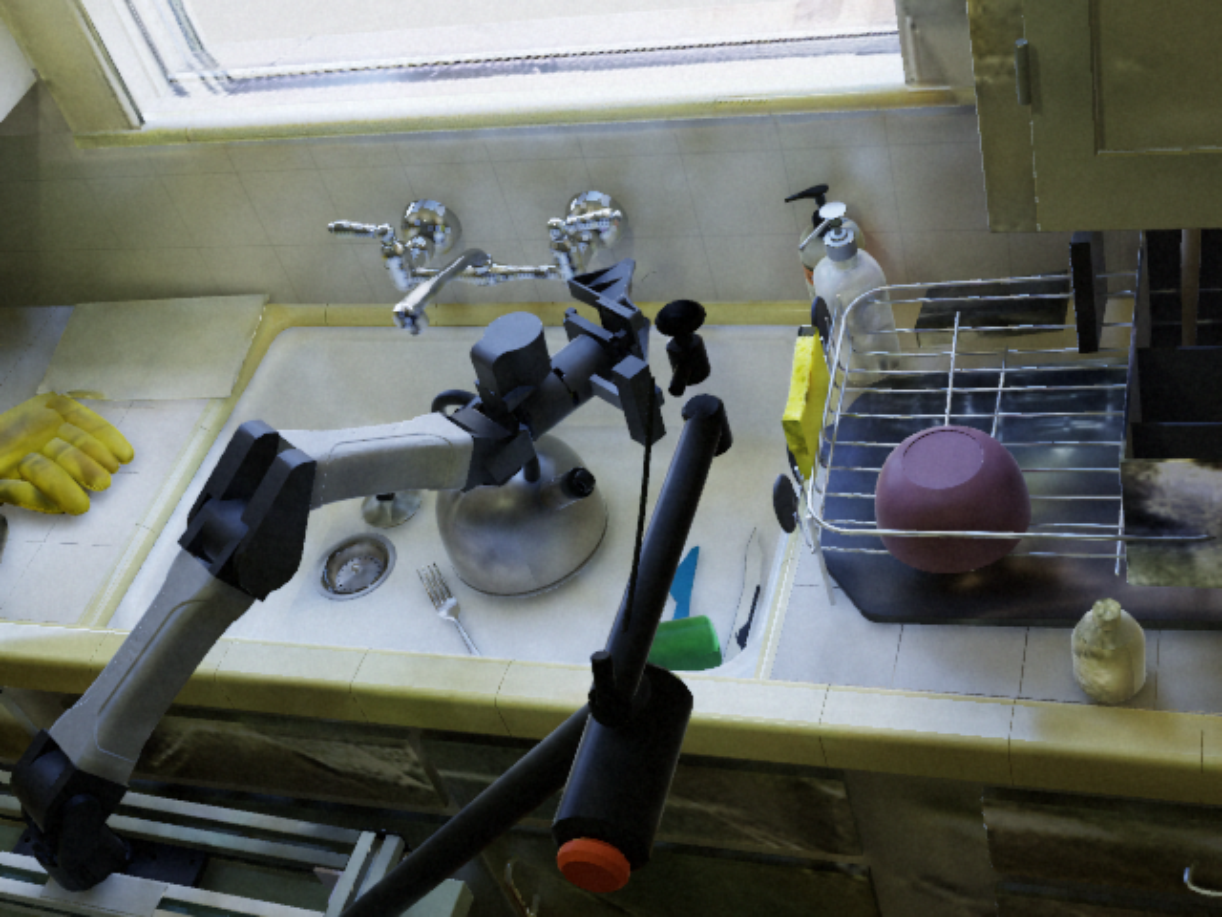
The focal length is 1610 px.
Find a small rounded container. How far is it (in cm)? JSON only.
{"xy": [1100, 646], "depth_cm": 129.9}
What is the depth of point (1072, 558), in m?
1.437
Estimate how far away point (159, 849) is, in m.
1.439
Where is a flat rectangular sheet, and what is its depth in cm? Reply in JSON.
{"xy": [178, 335], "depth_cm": 200.9}
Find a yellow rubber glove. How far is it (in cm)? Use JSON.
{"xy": [69, 440], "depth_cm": 188.3}
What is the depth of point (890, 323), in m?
1.629
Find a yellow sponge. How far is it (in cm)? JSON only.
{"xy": [799, 419], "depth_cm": 140.4}
